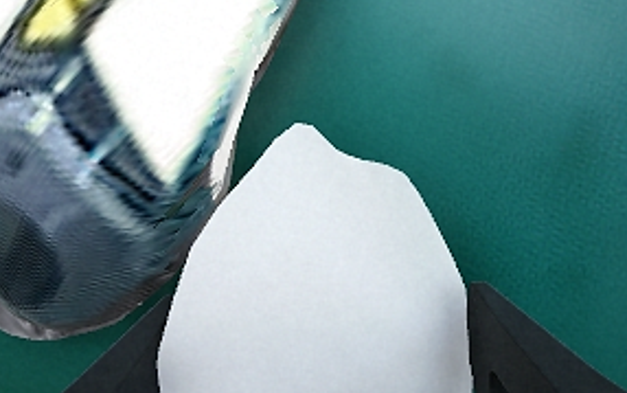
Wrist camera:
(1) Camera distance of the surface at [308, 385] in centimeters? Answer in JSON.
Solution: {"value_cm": 9.5}
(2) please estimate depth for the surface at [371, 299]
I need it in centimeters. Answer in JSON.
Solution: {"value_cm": 9.6}
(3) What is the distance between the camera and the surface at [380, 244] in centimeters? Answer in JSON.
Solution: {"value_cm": 9.8}
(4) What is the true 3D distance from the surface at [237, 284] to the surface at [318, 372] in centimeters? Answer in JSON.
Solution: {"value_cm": 1.9}
